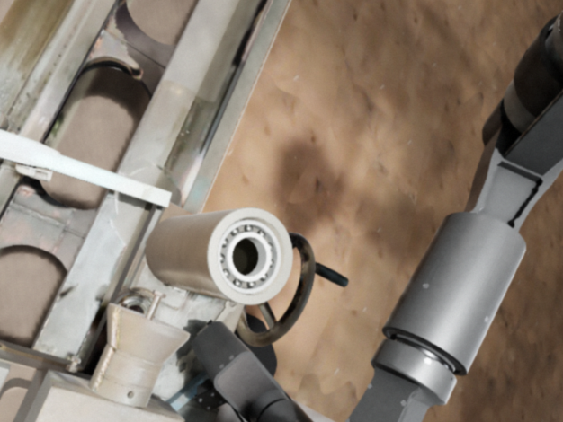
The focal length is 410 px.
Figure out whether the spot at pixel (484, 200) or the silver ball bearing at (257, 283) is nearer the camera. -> Of the silver ball bearing at (257, 283) and the spot at pixel (484, 200), the one in front from the camera's view is the spot at pixel (484, 200).
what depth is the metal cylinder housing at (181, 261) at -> Relative to the camera, the metal cylinder housing at (181, 261) sits at a depth of 0.40 metres.
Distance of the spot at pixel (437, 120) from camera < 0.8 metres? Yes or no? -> no
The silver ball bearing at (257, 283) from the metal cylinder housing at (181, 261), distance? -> Between the silver ball bearing at (257, 283) and the metal cylinder housing at (181, 261), the distance is 0.08 metres.
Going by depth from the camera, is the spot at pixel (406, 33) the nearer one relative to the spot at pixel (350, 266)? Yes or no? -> no
